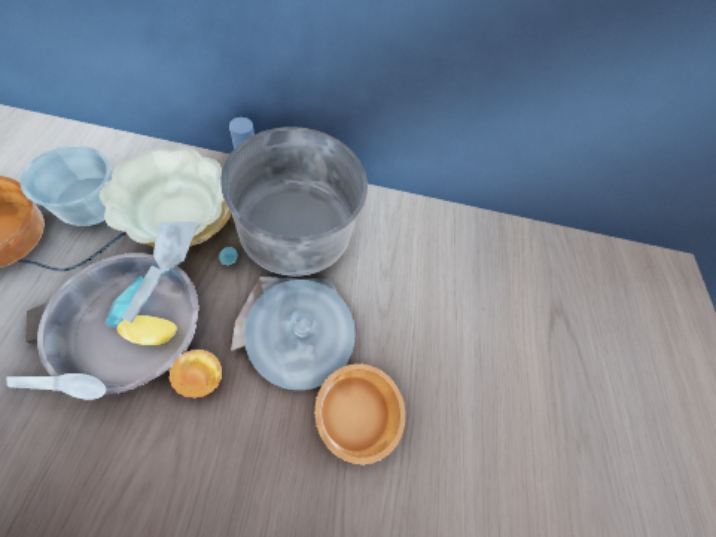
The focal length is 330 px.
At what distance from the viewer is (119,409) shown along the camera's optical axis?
234 mm

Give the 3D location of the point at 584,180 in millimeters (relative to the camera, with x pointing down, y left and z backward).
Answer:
(-90, -229, -353)

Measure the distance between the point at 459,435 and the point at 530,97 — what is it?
0.284 meters

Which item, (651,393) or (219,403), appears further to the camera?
(651,393)

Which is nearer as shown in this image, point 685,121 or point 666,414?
point 685,121

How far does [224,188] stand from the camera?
0.816ft

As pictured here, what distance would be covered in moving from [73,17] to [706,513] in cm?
66.1

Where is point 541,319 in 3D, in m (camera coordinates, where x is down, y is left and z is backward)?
(0.050, -0.177, -0.337)

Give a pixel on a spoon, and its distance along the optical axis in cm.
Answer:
[91,386], 20.5 cm

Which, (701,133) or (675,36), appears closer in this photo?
(675,36)

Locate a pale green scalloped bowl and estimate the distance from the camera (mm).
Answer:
(148, 191), 304 mm

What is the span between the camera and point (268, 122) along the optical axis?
332 millimetres

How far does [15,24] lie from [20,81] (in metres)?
0.077

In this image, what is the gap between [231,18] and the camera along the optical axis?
0.248 m

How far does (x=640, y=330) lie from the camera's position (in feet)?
1.155

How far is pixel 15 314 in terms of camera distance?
0.247 m

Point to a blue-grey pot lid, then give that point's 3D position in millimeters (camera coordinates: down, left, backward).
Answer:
(289, 339), at (59, 59, -267)

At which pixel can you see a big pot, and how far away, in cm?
(323, 183), 34.4 cm

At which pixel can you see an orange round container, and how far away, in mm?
[377, 406], 269 mm

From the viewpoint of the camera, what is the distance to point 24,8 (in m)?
0.255

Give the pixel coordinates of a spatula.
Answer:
(177, 235)

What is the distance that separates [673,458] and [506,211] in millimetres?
270

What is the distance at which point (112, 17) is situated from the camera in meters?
0.255
